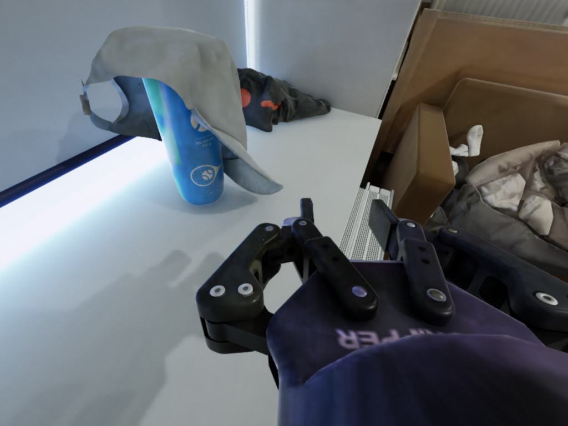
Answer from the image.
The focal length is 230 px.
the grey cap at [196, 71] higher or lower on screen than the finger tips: higher
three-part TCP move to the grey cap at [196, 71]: left by 13.1 centimeters, up by 9.8 centimeters, forward by 9.9 centimeters
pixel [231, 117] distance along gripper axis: 12.9 centimeters
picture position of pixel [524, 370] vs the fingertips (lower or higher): lower
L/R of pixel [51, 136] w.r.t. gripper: left
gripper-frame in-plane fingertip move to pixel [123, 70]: left by 18.2 centimeters, up by 9.6 centimeters
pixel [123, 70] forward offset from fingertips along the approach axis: 6.8 centimeters
